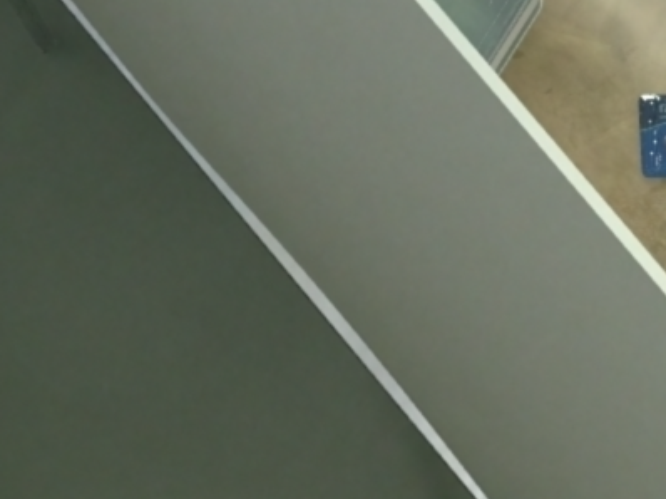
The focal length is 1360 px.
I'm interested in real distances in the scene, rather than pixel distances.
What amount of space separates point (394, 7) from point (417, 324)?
0.56m

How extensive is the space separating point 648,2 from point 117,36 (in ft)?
2.19

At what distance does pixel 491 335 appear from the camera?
81.5 cm

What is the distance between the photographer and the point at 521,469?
1.13m

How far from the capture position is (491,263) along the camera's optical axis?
2.223 ft

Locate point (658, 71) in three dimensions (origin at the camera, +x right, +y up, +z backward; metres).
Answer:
(0.399, 0.219, -1.678)

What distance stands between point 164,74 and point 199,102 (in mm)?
98

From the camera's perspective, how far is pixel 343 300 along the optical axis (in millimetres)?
1442

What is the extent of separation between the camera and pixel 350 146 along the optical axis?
777 mm

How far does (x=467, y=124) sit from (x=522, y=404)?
38.7 cm

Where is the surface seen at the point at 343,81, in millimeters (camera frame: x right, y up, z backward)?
(5, 83, -673)

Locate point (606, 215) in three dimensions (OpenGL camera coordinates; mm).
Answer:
(95, 12, -478)

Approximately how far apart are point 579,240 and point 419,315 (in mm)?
497

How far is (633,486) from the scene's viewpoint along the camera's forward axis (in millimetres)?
765

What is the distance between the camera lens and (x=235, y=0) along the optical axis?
2.517 feet

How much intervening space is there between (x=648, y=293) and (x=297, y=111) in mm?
392

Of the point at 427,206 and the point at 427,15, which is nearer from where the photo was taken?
the point at 427,15

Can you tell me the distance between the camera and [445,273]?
800 millimetres

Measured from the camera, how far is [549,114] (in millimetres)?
1665
